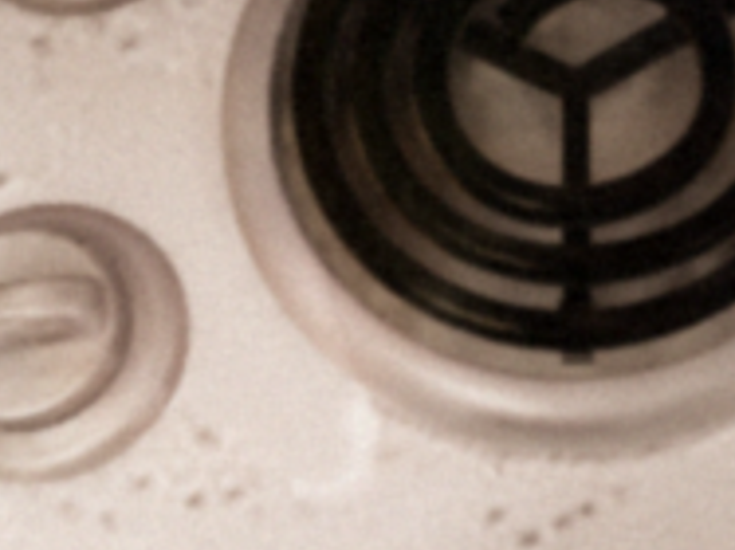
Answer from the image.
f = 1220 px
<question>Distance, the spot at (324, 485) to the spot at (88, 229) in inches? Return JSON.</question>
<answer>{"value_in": 2.6}</answer>
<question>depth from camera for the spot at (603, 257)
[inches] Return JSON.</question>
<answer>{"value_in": 8.1}</answer>
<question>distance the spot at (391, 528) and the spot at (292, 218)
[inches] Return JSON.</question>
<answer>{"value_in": 2.3}</answer>
